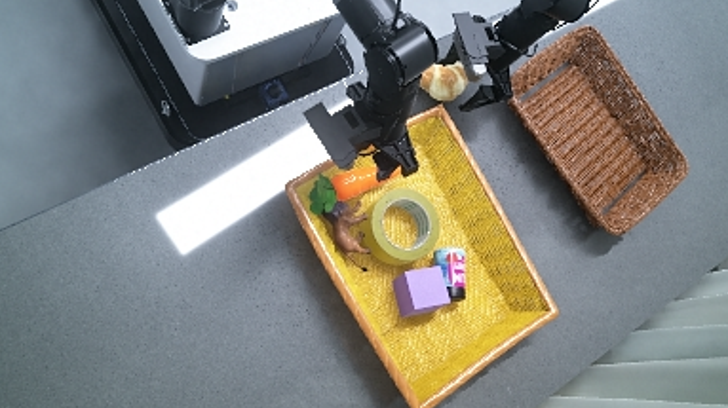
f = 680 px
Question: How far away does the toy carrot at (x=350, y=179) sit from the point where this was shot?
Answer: 1001 mm.

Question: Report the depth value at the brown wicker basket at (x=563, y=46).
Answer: 1173 mm.

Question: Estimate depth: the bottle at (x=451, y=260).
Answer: 1018 mm.

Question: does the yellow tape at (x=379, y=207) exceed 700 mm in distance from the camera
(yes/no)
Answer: Yes.

